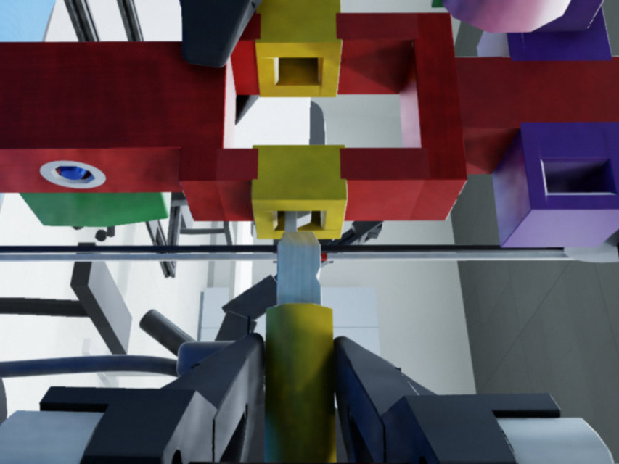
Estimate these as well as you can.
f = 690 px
the bow at (157, 121) z-depth	193 millimetres
the surface at (324, 156)/the surface at (436, 403) farther from lens	the surface at (324, 156)
farthest of the surface at (234, 349) and the surface at (374, 246)	the surface at (374, 246)
the surface at (88, 9) camera range	765 millimetres
farthest of the surface at (593, 454) and the surface at (125, 353)	the surface at (125, 353)
